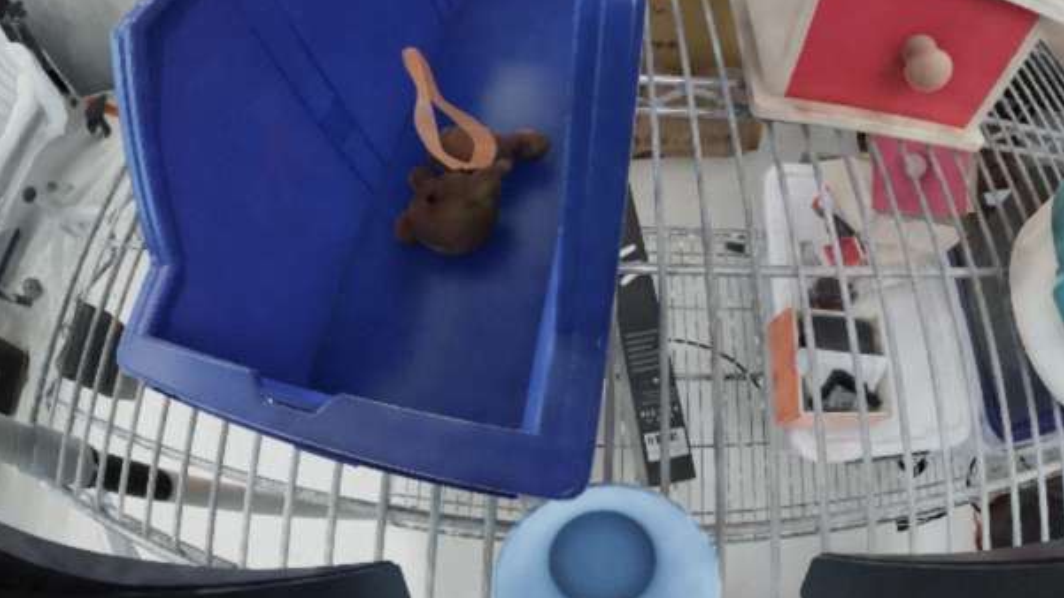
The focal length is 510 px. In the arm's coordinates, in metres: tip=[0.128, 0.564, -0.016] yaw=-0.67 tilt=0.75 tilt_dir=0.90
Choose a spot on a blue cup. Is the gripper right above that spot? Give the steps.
Blue cup: pixel (601, 561)
Where the gripper would land: (600, 555)
Offset right in the image ≈ 0.000 m
Offset up in the image ≈ -0.002 m
Image right, in the arm's axes = (cos(yaw), sin(yaw)) = (cos(-0.67), sin(-0.67)) = (0.784, -0.621)
Image up, in the arm's axes = (-sin(yaw), cos(yaw)) = (0.621, 0.784)
Move = offset right × image right + offset up × image up = 0.000 × (0.784, -0.621) + (-0.002) × (0.621, 0.784) = (-0.001, -0.002) m
Target = tip + move = (0.128, 0.564) + (-0.001, -0.002) = (0.127, 0.562) m
Length of the move = √((-0.001)² + (-0.002)²) = 0.002 m
Lined up (within 0.02 m)? 0.002 < 0.02, so yes
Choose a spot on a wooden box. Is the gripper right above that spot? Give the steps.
Wooden box: pixel (855, 66)
Where the gripper would land: (600, 555)
Offset right in the image ≈ 0.126 m
Offset up in the image ≈ 0.195 m
Image right, in the arm's axes = (cos(yaw), sin(yaw)) = (cos(-0.67), sin(-0.67)) = (0.784, -0.621)
Image up, in the arm's axes = (-sin(yaw), cos(yaw)) = (0.621, 0.784)
Move = offset right × image right + offset up × image up = 0.126 × (0.784, -0.621) + 0.195 × (0.621, 0.784) = (0.220, 0.075) m
Target = tip + move = (0.128, 0.564) + (0.220, 0.075) = (0.348, 0.639) m
Length of the move = √(0.220² + 0.075²) = 0.232 m
Lined up (within 0.02 m)? 0.232 ≥ 0.02, so no
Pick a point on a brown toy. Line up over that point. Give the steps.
Brown toy: pixel (464, 213)
Where the gripper would land: (600, 555)
Offset right in the image ≈ -0.049 m
Offset up in the image ≈ 0.118 m
Image right, in the arm's axes = (cos(yaw), sin(yaw)) = (cos(-0.67), sin(-0.67)) = (0.784, -0.621)
Image up, in the arm's axes = (-sin(yaw), cos(yaw)) = (0.621, 0.784)
Move = offset right × image right + offset up × image up = -0.049 × (0.784, -0.621) + 0.118 × (0.621, 0.784) = (0.035, 0.123) m
Target = tip + move = (0.128, 0.564) + (0.035, 0.123) = (0.163, 0.687) m
Length of the move = √(0.035² + 0.123²) = 0.128 m
Already lined up (within 0.02 m)? 0.128 ≥ 0.02, so no
